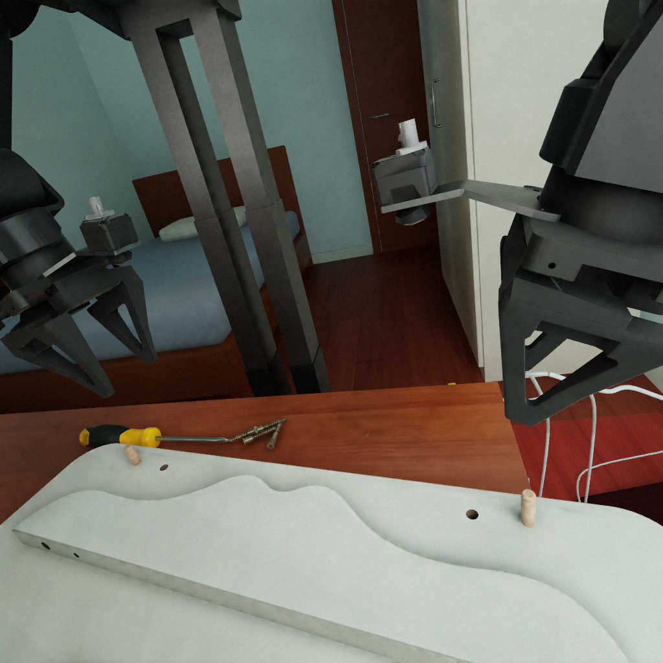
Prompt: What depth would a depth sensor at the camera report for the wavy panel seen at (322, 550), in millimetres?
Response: 239

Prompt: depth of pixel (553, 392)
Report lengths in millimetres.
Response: 197

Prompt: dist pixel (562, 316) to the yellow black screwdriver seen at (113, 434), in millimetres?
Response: 523

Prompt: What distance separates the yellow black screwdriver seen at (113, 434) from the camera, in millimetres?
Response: 512

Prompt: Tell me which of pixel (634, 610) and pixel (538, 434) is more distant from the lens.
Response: pixel (538, 434)

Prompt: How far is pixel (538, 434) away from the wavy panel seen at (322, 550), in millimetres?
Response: 1279

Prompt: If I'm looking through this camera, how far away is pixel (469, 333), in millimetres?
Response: 1702

